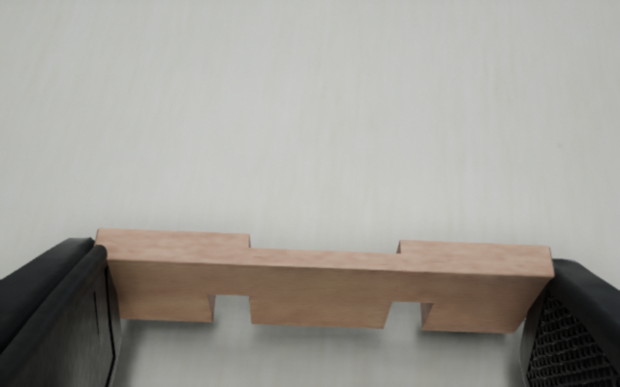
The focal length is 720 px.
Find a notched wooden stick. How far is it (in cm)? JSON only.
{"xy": [303, 288], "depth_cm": 12.0}
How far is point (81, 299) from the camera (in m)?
0.10
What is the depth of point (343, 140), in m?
0.17
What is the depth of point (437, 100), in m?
0.17
